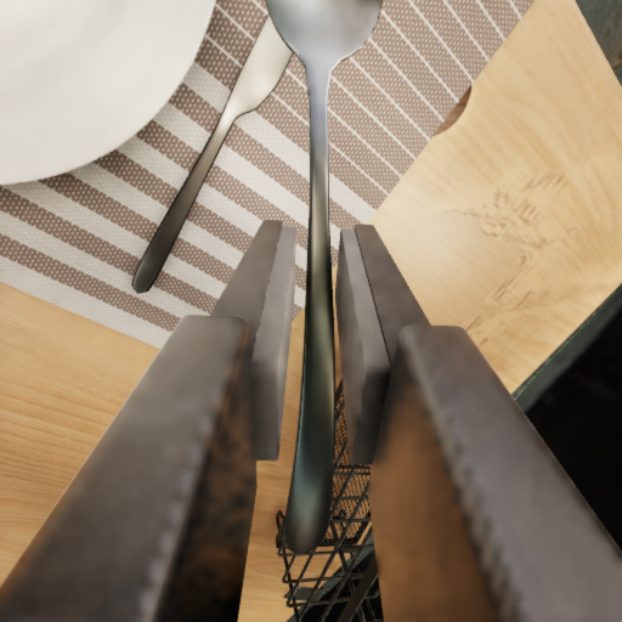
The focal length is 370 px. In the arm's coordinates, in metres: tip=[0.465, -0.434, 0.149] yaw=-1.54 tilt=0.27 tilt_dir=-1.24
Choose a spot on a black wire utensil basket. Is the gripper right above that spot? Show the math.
Black wire utensil basket: pixel (362, 594)
Spot straight below the gripper: (251, 178)
Error right in the picture: about 0.037 m
Error up in the picture: about -0.187 m
Picture right, in the arm's axes = (cos(yaw), sin(yaw)) = (cos(-1.54), sin(-1.54)) = (0.031, -1.000)
Picture up, in the arm's axes = (-sin(yaw), cos(yaw)) = (1.000, 0.031)
Move = error right * picture right + error up * picture up = 0.037 * (0.031, -1.000) + (-0.187) * (1.000, 0.031) = (-0.186, -0.043) m
New position = tip + move = (0.465, -0.434) + (-0.186, -0.043) = (0.279, -0.477) m
Length of the move = sqrt((-0.186)^2 + (-0.043)^2) = 0.191 m
Lined up (within 0.02 m)? 0.191 >= 0.02, so no
